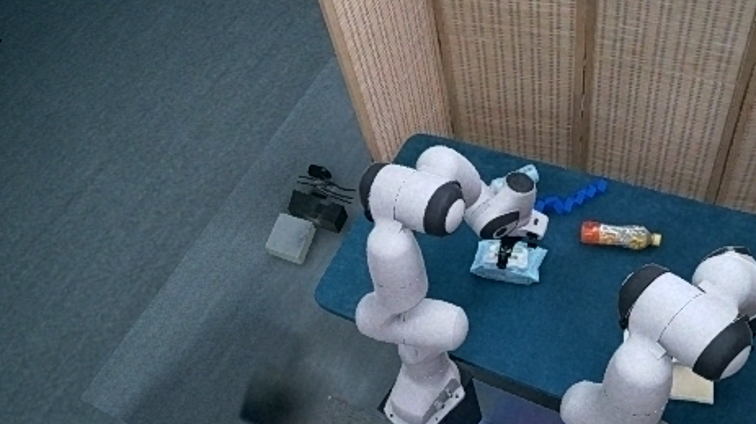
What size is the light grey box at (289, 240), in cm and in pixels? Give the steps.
True size ~ 19.4 cm
Endpoints: (282, 259), (298, 218)
Size in the image = sqrt((298 - 282)**2 + (259 - 218)**2) = 44 px
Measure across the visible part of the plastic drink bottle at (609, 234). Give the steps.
True size ~ 19.0 cm
Endpoints: (581, 232), (652, 238)
Size in the image = sqrt((652 - 581)**2 + (238 - 232)**2) = 71 px
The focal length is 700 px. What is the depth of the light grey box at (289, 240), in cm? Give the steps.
Depth = focal length * true size / size in the image = 700 * 19.4 / 44 = 308.6 cm
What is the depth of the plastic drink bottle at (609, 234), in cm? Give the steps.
Depth = focal length * true size / size in the image = 700 * 19.0 / 71 = 187.3 cm
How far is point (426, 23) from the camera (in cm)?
228.3
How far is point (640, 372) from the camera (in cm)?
109.7
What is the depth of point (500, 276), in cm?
194.8
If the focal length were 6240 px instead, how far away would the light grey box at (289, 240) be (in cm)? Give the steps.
Depth = focal length * true size / size in the image = 6240 * 19.4 / 44 = 2751.3 cm
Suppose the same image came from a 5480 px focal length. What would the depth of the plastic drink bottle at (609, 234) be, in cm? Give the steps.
Depth = focal length * true size / size in the image = 5480 * 19.0 / 71 = 1466.5 cm
